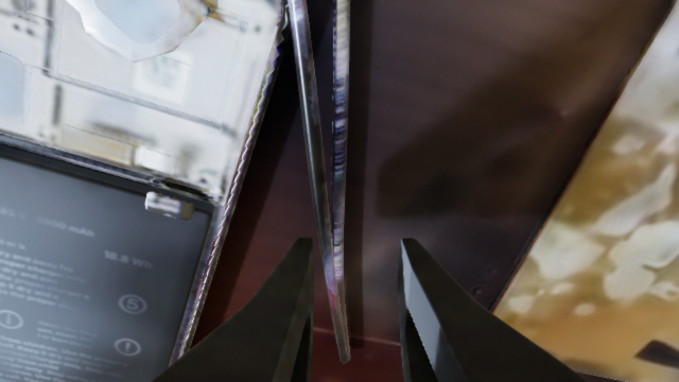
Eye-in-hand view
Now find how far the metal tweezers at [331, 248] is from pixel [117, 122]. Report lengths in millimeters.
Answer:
53 mm
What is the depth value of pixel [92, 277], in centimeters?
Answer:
13.2 cm
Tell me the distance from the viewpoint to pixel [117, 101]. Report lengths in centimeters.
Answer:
11.0 cm
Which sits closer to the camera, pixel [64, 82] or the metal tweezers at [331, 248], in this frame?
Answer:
pixel [64, 82]
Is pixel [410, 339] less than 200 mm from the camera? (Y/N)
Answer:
Y
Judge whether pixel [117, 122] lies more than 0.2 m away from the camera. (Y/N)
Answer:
N
